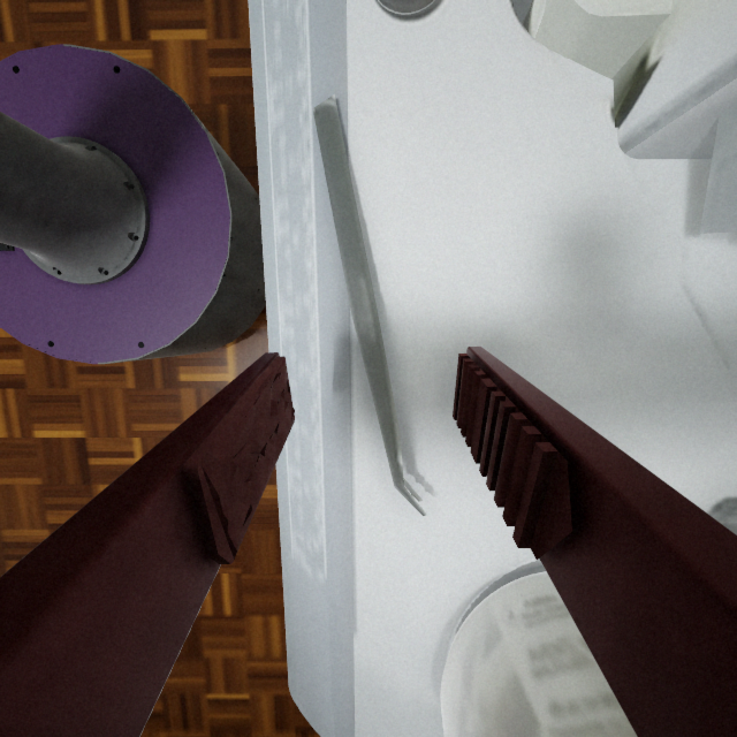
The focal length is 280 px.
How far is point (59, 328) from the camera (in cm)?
54.6
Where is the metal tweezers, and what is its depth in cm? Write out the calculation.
Position in the image: (378, 385)
Edges: (320, 103), (408, 500)
Size in the image = sqrt((408 - 320)**2 + (500 - 103)**2) = 407 px
Physical size ~ 13.9 cm
Distance from the camera = focal length * physical size / size in the image = 280 * 13.9 / 407 = 9.6 cm
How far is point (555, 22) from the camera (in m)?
0.086
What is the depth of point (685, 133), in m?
0.083
